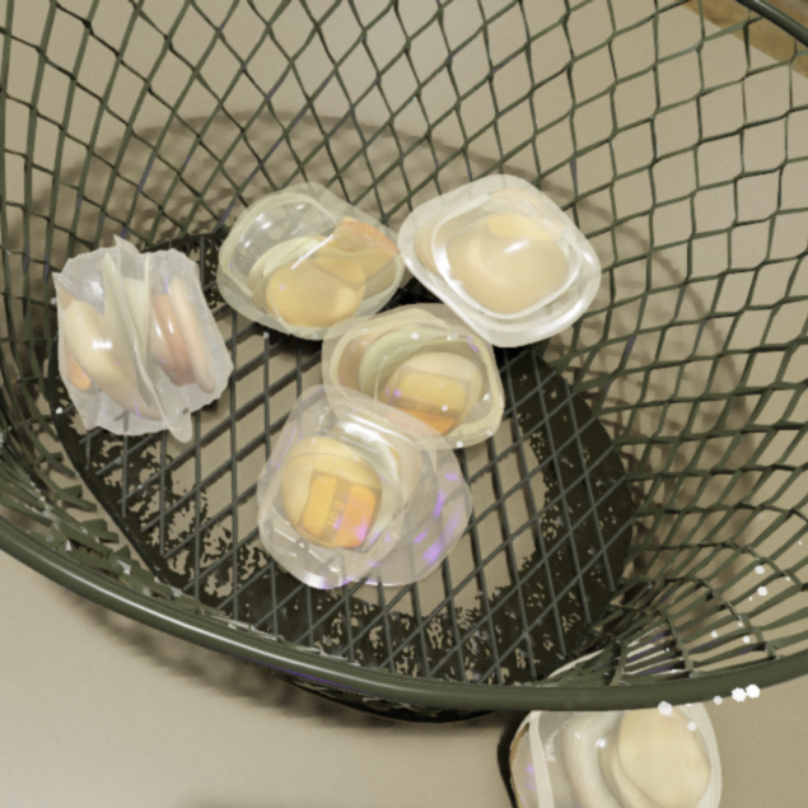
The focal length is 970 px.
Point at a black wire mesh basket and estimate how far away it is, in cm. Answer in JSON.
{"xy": [210, 631], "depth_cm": 11.0}
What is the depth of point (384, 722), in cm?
21.6
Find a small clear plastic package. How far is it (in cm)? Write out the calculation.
Position in the image: (325, 510)
Opposite edges: (271, 455), (454, 547)
Apparent span = sqrt((454 - 271)**2 + (547 - 455)**2) = 205 px
Actual span ~ 4.7 cm
Distance = focal length * actual span / apparent span = 970 * 4.7 / 205 = 22.2 cm
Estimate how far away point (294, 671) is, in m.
0.111
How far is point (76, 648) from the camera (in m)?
0.208
